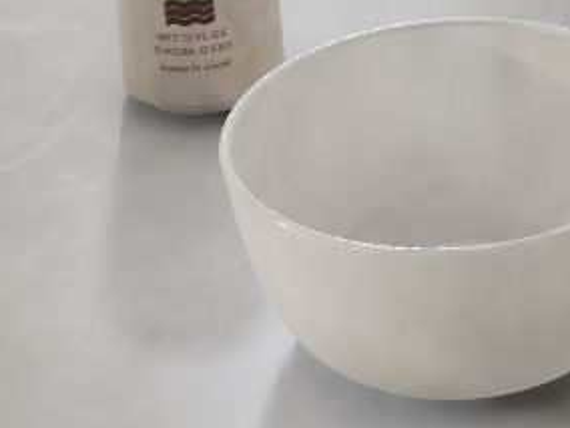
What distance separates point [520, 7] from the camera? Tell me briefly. It's about 48.3 inches away.
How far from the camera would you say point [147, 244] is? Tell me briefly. About 43.1 inches.
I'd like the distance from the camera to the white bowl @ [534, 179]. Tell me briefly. That's 41.9 inches.
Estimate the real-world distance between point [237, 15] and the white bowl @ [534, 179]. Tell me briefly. My estimate is 5.9 inches.
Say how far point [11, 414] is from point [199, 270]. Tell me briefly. roughly 4.1 inches
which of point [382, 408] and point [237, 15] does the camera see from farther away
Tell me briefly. My answer is point [237, 15].
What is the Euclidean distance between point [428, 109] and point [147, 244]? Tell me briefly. Around 4.6 inches, point to point.
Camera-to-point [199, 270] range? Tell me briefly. Depth: 42.4 inches.
